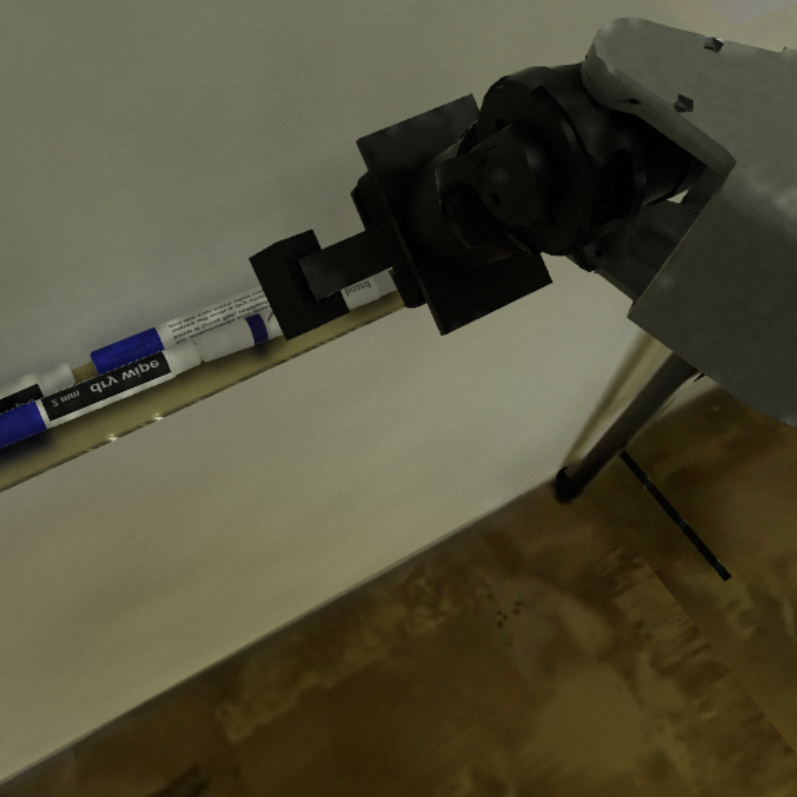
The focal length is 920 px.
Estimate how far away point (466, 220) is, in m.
0.375
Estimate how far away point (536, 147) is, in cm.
31.2
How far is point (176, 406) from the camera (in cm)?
54.8
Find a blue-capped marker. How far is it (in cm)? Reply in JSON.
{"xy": [115, 383], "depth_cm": 53.5}
